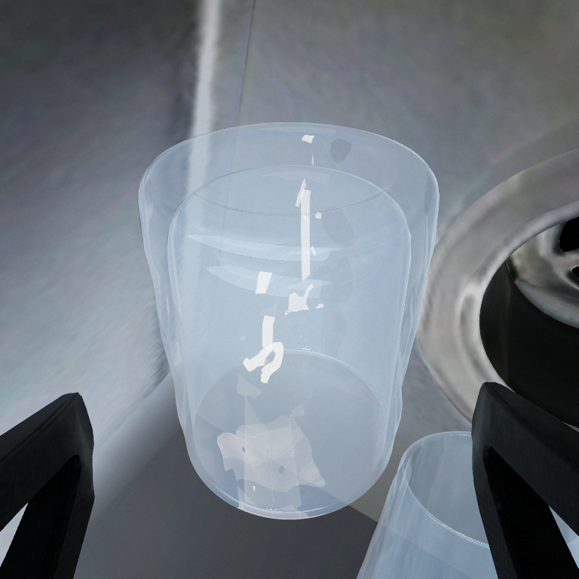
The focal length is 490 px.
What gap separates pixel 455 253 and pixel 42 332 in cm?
11.2

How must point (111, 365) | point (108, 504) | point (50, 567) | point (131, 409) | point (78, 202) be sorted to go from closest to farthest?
point (50, 567)
point (78, 202)
point (111, 365)
point (131, 409)
point (108, 504)

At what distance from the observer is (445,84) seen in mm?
117

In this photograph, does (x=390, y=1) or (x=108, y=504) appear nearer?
(x=390, y=1)

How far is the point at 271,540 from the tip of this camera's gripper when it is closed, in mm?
148

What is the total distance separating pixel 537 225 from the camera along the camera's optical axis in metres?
0.13

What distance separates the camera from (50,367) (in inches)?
5.15

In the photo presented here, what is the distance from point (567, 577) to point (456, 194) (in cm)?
8.8

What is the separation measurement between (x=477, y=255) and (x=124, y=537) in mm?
185

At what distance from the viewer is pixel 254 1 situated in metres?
0.13

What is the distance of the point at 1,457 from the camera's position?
73 millimetres

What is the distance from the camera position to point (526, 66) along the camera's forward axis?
0.11 m

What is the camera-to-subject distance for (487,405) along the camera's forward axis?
0.312 ft

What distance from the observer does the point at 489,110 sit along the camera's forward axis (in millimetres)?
116

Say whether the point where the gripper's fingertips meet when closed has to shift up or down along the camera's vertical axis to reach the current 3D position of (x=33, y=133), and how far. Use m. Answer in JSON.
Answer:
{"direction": "up", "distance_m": 0.055}

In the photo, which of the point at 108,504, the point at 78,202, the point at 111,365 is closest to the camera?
the point at 78,202

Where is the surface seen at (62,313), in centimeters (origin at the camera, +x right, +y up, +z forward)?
(-5.7, -0.6, 12.4)

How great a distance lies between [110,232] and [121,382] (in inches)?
2.57

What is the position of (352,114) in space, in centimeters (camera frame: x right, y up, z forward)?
(1.7, 4.7, 13.1)

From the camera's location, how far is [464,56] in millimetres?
112

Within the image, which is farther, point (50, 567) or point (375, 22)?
point (375, 22)

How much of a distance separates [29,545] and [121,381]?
8.4 centimetres

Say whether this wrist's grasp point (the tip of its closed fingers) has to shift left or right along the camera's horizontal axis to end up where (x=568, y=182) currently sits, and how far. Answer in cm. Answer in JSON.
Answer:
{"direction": "right", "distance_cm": 6.8}

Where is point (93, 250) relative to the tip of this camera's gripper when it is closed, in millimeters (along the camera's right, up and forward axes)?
(-47, 35, 21)

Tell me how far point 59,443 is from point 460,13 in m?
0.12

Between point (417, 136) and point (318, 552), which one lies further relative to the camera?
point (318, 552)

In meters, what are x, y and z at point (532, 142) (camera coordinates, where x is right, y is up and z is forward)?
(0.057, 0.034, 0.115)
